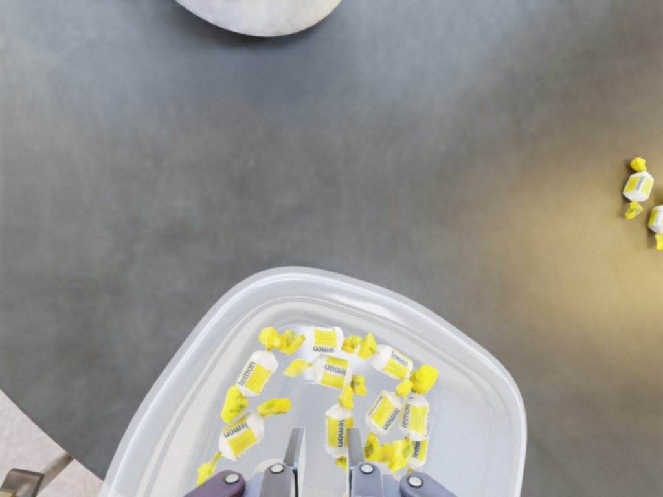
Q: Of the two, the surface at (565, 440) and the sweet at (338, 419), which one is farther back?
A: the surface at (565, 440)
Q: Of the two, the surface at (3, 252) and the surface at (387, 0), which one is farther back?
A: the surface at (387, 0)
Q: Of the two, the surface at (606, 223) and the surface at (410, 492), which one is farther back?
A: the surface at (606, 223)
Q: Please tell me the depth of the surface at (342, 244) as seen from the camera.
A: 0.194 m
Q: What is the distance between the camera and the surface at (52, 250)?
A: 0.159 m
